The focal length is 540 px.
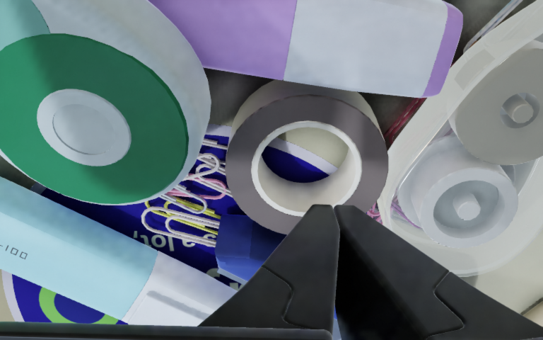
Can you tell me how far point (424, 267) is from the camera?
76 millimetres

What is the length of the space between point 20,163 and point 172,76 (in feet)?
0.14

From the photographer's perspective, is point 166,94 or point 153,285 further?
point 153,285

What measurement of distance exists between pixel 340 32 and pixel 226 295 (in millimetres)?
89

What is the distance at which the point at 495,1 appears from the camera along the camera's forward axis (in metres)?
0.13

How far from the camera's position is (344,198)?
13.8cm

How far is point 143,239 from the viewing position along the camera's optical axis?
16.5 centimetres

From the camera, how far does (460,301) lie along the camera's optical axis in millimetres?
66

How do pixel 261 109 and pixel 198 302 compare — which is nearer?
pixel 261 109

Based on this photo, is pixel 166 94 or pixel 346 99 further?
pixel 346 99

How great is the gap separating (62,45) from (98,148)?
0.02 metres

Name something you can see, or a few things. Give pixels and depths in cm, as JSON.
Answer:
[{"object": "paper clips", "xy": [174, 200], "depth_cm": 15.3}, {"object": "light blue block", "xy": [32, 229], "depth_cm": 14.5}]

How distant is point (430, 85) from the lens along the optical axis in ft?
0.40

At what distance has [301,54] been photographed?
0.12 m

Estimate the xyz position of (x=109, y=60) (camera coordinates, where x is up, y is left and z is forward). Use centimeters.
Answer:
(2.0, 3.0, 10.0)

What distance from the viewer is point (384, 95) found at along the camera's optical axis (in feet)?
0.46

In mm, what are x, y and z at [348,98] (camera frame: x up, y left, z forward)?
(17, -18, 129)

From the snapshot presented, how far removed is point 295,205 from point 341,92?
33mm
